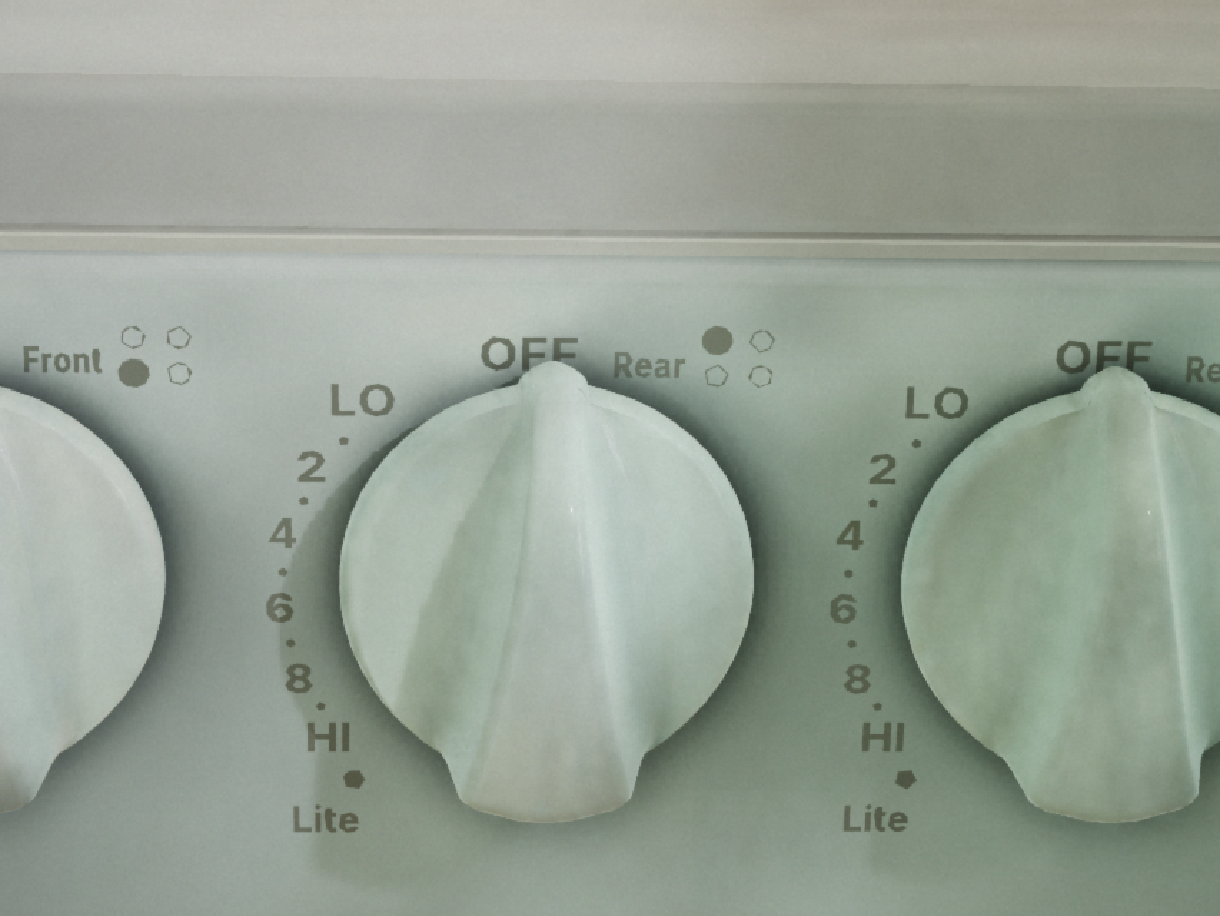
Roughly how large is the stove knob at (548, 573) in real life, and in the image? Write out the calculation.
Actual size ≈ 5.2 cm
Edges: (420, 738), (670, 420)
Size in pixels = √((670 − 420)² + (738 − 420)²) = 405 px
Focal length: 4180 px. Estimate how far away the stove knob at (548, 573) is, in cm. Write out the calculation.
Distance = focal length × actual size / size in pixels = 4180 × 5.2 / 405 = 53.7 cm
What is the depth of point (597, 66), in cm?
49.9
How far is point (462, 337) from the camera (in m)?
0.51
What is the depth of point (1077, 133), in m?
0.51
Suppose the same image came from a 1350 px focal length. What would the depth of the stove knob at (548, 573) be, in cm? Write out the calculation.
Distance = focal length × actual size / size in pixels = 1350 × 5.2 / 405 = 17.3 cm
